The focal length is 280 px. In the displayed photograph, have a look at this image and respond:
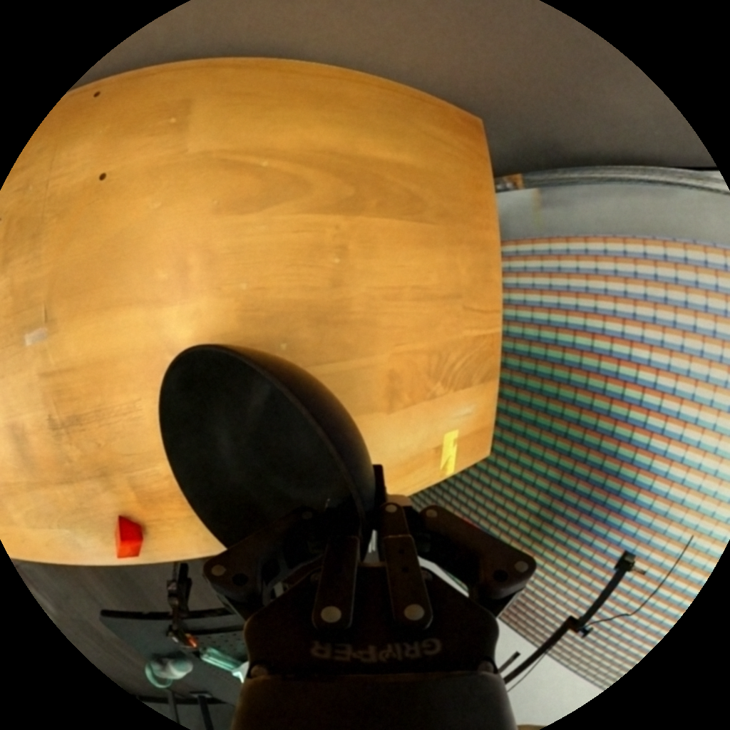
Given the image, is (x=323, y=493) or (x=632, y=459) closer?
(x=323, y=493)

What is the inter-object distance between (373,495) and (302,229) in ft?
0.781

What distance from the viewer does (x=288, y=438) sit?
19.5 centimetres

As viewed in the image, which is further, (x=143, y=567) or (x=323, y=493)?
(x=143, y=567)

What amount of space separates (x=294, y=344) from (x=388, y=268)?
0.432 ft

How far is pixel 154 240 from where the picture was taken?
183 mm

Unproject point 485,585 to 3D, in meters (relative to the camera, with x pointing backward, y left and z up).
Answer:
(-0.070, -0.043, -0.078)

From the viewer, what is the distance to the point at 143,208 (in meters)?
0.169

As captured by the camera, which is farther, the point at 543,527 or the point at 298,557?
the point at 543,527

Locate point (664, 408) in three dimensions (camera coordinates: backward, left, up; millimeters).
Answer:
(-299, -560, -82)

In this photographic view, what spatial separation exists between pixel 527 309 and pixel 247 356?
25.24 inches

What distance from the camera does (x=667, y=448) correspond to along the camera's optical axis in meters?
0.286

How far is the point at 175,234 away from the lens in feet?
0.628

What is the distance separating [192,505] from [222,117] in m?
0.364

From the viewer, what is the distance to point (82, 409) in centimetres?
17.2

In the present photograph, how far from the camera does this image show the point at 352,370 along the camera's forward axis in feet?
0.990

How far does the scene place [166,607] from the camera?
0.884 m
